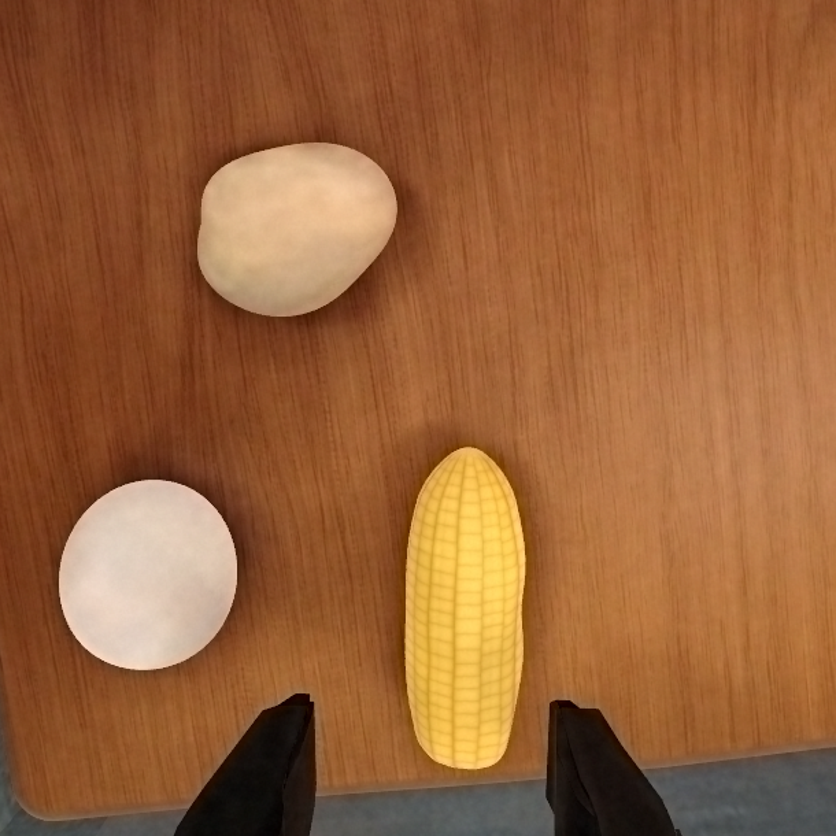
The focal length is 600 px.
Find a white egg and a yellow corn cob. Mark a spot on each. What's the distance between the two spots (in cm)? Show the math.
White egg: at (137, 568), depth ≈ 14.4 cm
Yellow corn cob: at (455, 617), depth ≈ 14.9 cm
Gap across the image ≈ 7.8 cm
Depth gap = 14.9 - 14.4 = 0.5 cm
Total distance = √(gap across the image² + depth gap²) = √(7.8² + 0.5²) = 7.8 cm
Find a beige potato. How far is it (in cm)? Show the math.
Pixel: (291, 256)
Edge pixels: (200, 229), (392, 229)
Size in the image = 392 - 200 = 192 px
Actual size ≈ 4.7 cm
Depth = focal length · actual size / size in the image = 600 · 4.7 / 192 = 14.7 cm
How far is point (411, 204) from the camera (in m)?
0.174
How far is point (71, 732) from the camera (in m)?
0.191
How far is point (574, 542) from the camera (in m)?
0.181
